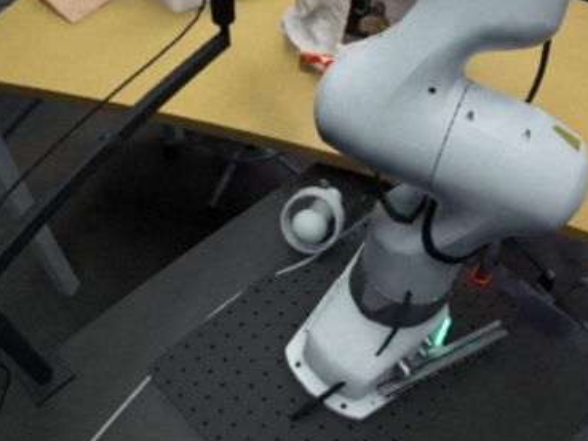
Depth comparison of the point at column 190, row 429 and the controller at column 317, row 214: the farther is the controller at column 317, row 214.
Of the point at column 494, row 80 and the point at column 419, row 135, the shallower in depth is the point at column 419, row 135.
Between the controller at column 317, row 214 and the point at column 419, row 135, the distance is 364mm.
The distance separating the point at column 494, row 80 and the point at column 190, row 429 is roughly 832mm.
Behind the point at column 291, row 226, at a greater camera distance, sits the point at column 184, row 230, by 1233mm.
